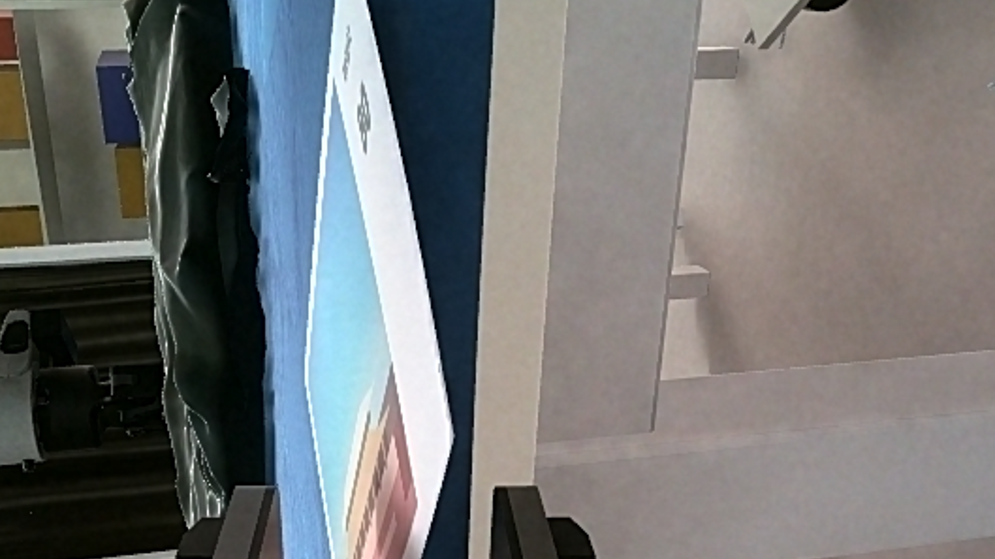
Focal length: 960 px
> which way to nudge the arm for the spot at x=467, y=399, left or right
right
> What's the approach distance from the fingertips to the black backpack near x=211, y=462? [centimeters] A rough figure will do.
around 30 centimeters
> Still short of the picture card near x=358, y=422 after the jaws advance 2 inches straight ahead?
nope
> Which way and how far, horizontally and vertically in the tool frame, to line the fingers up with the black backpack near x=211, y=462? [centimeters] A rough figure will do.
left: 9 centimeters, down: 17 centimeters
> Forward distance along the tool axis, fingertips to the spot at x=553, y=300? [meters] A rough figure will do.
around 0.08 meters
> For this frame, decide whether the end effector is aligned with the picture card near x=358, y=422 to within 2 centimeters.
yep
